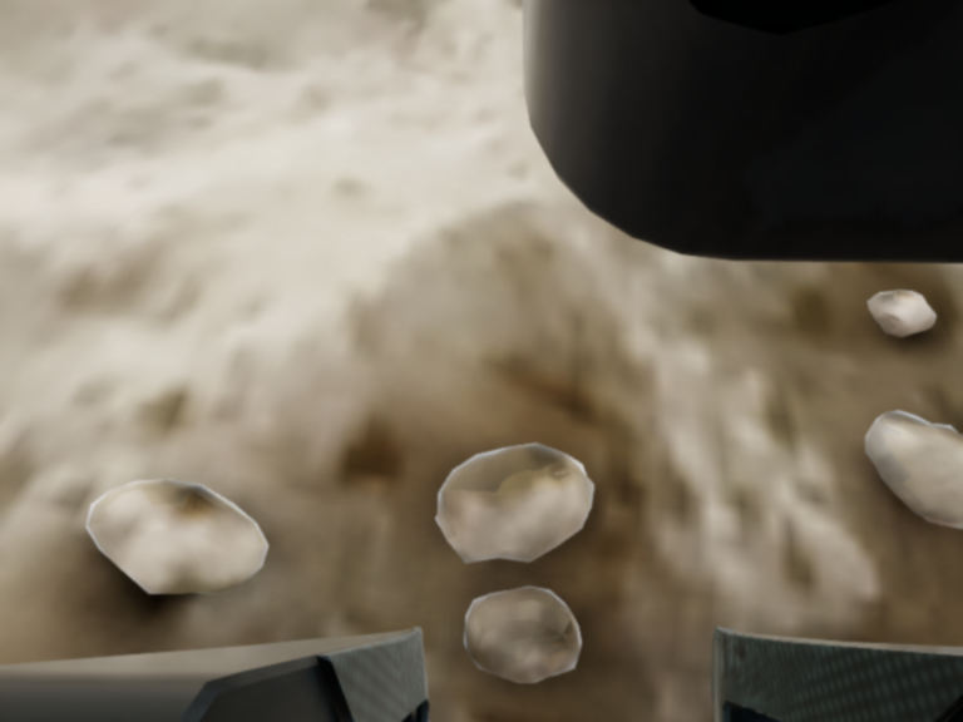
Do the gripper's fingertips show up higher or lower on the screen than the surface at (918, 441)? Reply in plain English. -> In the image, the gripper's fingertips appear lower than the surface at (918, 441).
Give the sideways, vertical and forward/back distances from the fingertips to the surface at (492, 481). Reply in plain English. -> The surface at (492, 481) is 11 millimeters to the left, 28 millimeters up and 6 millimeters forward.
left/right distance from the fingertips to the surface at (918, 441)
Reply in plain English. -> 65 millimeters to the right, approximately.
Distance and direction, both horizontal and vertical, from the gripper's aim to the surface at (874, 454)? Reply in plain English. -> Jog 61 millimeters to the right and 30 millimeters up.
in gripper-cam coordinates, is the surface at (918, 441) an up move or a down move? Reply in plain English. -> Up, toward the surface at (918, 441).
